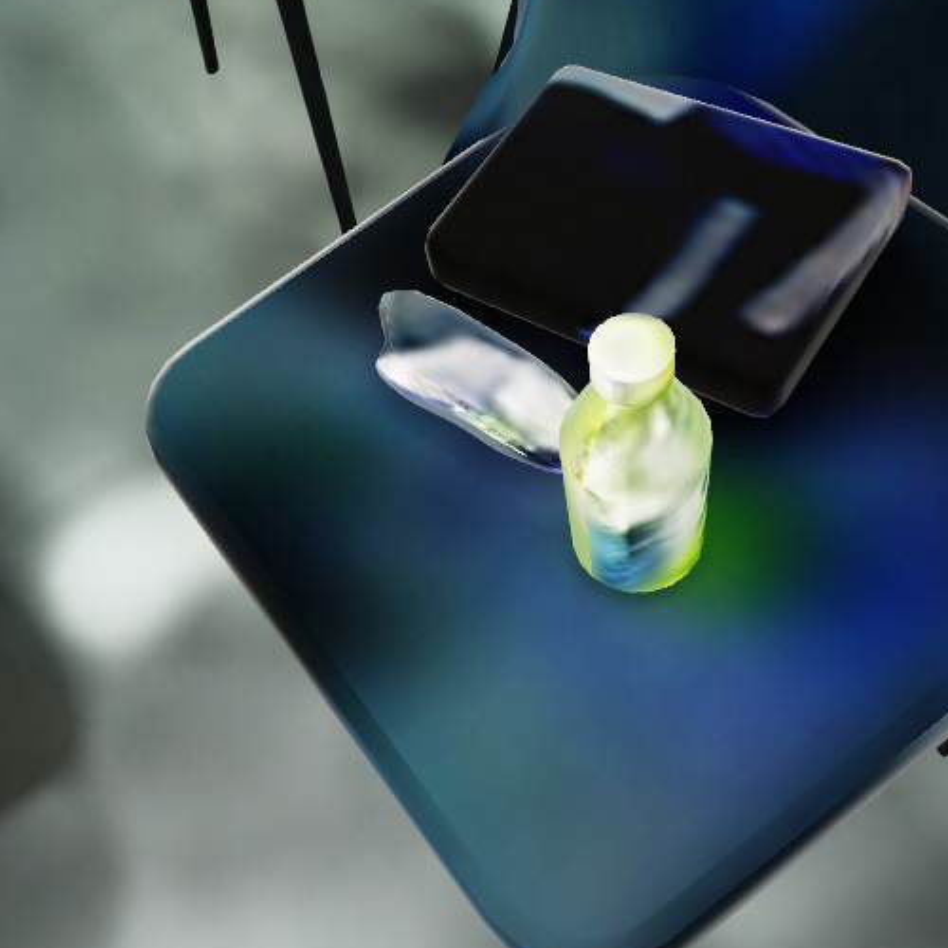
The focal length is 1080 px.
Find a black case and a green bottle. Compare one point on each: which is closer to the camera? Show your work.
Black case: pixel (791, 217), depth ≈ 56.2 cm
Green bottle: pixel (630, 473), depth ≈ 43.8 cm
Depths: 43.8 < 56.2
Answer: green bottle
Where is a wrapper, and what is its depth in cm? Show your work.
Position in the image: (459, 391)
Edges: (451, 421), (500, 335)
Size in pixels = √((500 - 451)² + (421 - 335)²) = 99 px
Physical size ≈ 5.3 cm
Distance = focal length · physical size / size in pixels = 1080 · 5.3 / 99 = 57.8 cm
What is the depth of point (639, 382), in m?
0.399
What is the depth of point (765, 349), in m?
0.529
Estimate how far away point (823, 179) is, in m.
0.569
